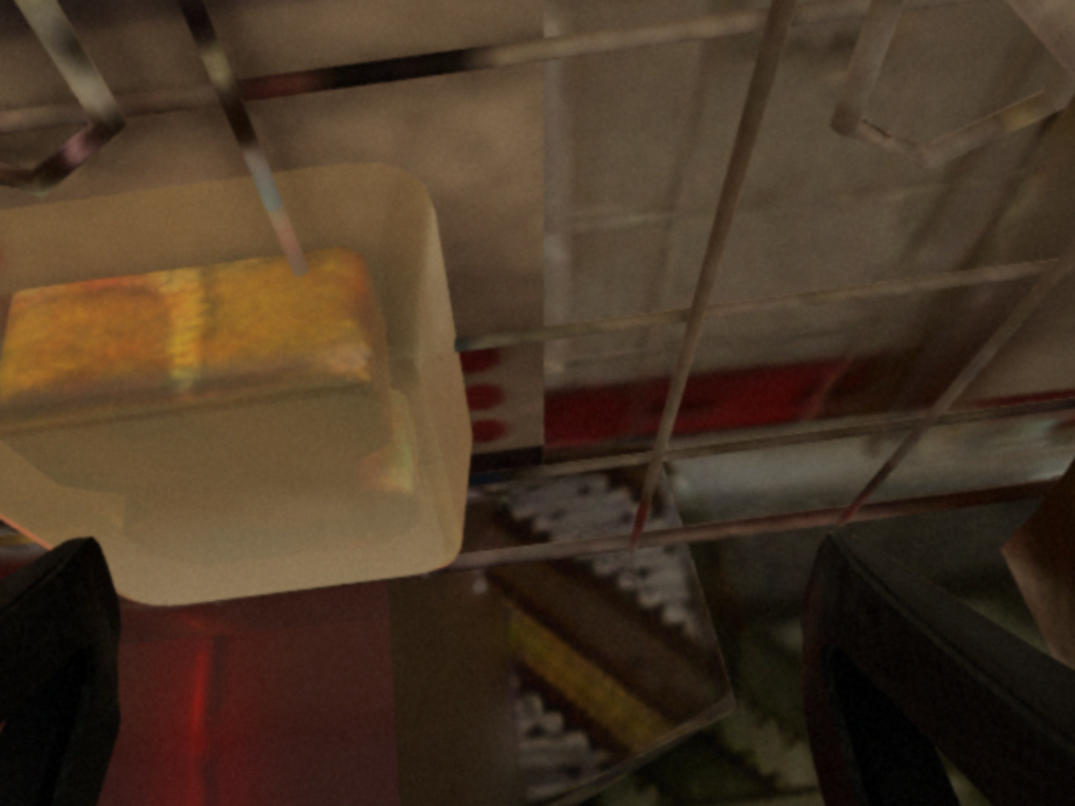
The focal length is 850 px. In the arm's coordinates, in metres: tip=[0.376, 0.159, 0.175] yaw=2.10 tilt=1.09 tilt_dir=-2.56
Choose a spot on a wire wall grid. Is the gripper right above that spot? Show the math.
Wire wall grid: pixel (841, 514)
Where the gripper would land: (524, 764)
Offset right in the image ≈ 0.078 m
Offset up in the image ≈ 0.042 m
Image right, in the arm's axes = (cos(yaw), sin(yaw)) = (cos(2.10), sin(2.10)) = (-0.505, 0.863)
Image up, in the arm's axes = (-sin(yaw), cos(yaw)) = (-0.863, -0.505)
Move = offset right × image right + offset up × image up = 0.078 × (-0.505, 0.863) + 0.042 × (-0.863, -0.505) = (-0.076, 0.046) m
Goal = tip + move = (0.376, 0.159) + (-0.076, 0.046) = (0.300, 0.205) m
Length of the move = √((-0.076)² + 0.046²) = 0.089 m
Lined up (within 0.02 m)? 0.089 ≥ 0.02, so no
